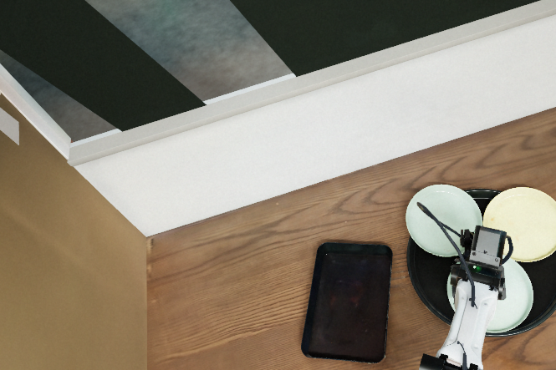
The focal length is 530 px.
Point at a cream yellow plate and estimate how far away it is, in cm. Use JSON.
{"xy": [521, 215], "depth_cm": 127.8}
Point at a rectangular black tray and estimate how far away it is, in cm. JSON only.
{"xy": [355, 291], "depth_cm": 124.7}
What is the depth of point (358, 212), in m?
1.388
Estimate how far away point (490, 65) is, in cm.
129.3
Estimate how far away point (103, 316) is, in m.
1.117
